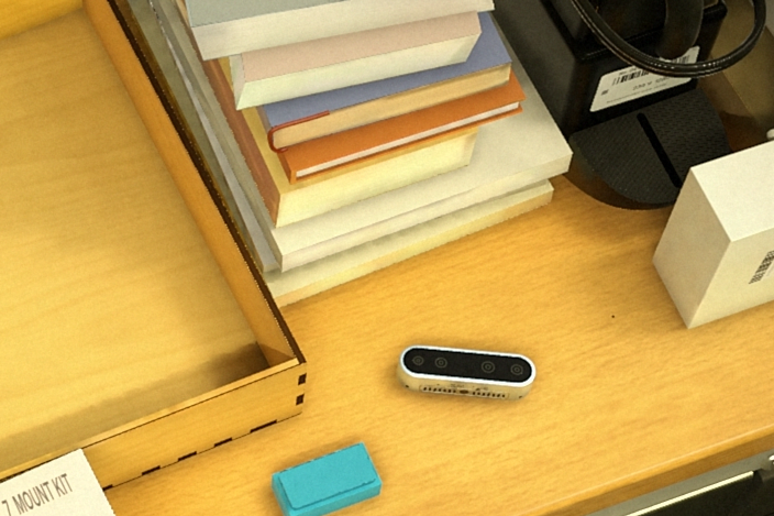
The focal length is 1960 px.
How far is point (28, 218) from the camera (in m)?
1.362
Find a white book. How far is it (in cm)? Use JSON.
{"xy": [495, 164], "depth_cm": 132.5}
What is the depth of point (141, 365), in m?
1.311
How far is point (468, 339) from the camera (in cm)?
132.9
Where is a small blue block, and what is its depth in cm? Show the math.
Pixel: (322, 492)
Endpoints: (278, 502), (374, 467)
Size in the image = sqrt((374 - 278)^2 + (502 - 467)^2) = 102 px
Actual size ≈ 6.6 cm
Depth = focal length * actual size / size in the image = 1960 * 6.6 / 102 = 126.8 cm
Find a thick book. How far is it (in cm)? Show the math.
Pixel: (336, 69)
Endpoints: (232, 82), (481, 32)
Size in the image = sqrt((481 - 232)^2 + (82 - 32)^2) = 254 px
Actual size ≈ 15.4 cm
Depth = focal length * actual size / size in the image = 1960 * 15.4 / 254 = 118.8 cm
